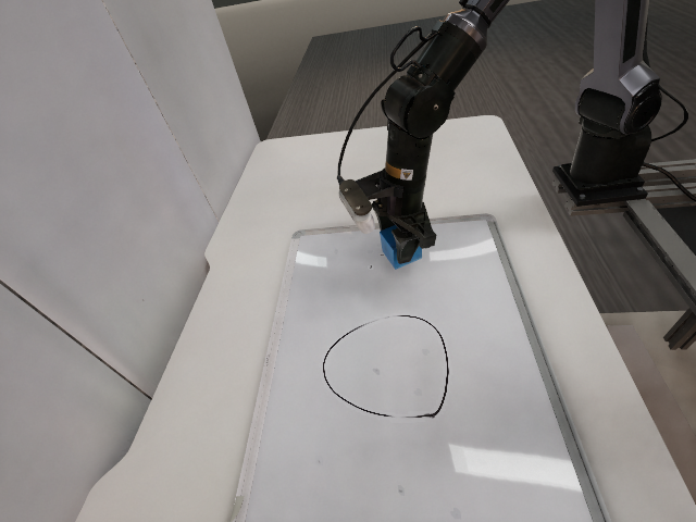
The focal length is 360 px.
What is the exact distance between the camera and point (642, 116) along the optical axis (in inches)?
20.28

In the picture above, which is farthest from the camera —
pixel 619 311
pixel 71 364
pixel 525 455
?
pixel 619 311

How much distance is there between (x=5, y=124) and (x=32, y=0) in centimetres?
16.7

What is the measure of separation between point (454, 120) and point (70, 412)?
102.7 cm

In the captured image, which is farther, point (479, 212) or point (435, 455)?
point (479, 212)

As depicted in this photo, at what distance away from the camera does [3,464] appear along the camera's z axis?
37.2 centimetres

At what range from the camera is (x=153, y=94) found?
2.105ft

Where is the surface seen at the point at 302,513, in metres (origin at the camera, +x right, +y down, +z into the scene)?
(-0.050, 0.281, 0.400)

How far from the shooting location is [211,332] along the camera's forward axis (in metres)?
0.615

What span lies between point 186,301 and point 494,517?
600mm

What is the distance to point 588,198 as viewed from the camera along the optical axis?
23.91 inches

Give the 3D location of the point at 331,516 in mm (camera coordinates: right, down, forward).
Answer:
(-18, 279, 394)

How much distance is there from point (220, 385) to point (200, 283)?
280 millimetres

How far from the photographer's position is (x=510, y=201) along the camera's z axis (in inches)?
28.82

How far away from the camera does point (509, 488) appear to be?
38.7 centimetres

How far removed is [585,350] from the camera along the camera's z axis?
49.6cm

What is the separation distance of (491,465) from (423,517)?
0.093 metres

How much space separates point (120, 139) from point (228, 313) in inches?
12.77

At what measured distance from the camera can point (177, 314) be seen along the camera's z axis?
0.672 meters

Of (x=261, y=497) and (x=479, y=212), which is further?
(x=479, y=212)

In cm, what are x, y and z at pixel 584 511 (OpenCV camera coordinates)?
(24.1, 25.5, 36.6)

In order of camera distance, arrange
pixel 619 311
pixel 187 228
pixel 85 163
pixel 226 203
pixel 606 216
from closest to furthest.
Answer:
pixel 85 163, pixel 187 228, pixel 226 203, pixel 619 311, pixel 606 216

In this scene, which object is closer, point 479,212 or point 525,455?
point 525,455
